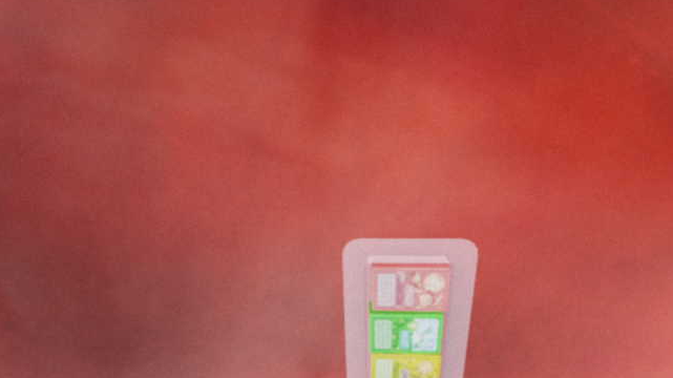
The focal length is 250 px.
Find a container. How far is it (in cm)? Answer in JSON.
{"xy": [425, 299], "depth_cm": 8.2}
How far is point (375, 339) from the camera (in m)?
0.09
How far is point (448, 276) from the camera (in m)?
0.08
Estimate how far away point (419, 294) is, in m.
0.08
